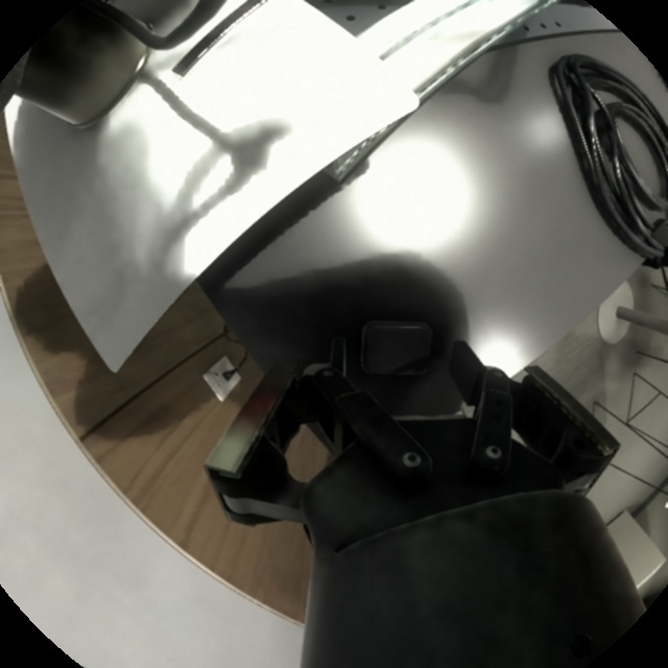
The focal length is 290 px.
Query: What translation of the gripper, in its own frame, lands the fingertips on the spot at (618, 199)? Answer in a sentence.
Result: It's 17.8 cm to the right, 11.9 cm up and 1.4 cm forward.
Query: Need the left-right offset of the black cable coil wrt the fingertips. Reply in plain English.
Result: Roughly 14.1 cm to the right for the black cable coil.
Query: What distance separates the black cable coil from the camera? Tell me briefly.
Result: Roughly 11.1 cm from the viewpoint.
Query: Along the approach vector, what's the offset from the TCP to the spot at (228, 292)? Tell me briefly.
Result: About 0.7 cm.
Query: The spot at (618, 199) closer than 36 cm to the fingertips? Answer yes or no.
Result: Yes.
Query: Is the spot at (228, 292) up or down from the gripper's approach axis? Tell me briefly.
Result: Move the gripper up.
